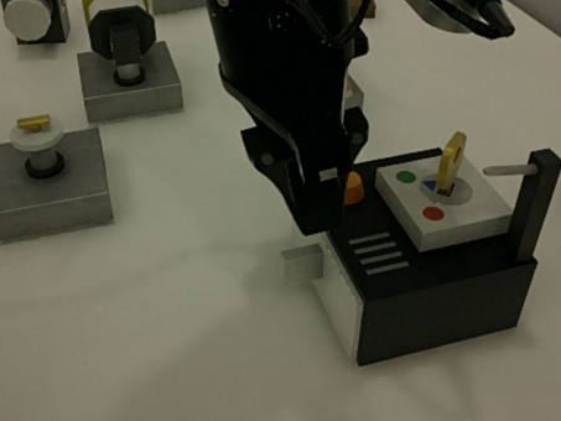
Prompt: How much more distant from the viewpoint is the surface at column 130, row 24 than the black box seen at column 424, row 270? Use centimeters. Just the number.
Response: 17.5

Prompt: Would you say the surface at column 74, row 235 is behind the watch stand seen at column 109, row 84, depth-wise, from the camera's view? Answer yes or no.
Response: no

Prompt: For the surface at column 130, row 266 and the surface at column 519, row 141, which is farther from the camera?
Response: surface at column 519, row 141

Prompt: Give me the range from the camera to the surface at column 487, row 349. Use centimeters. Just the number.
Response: 40.9

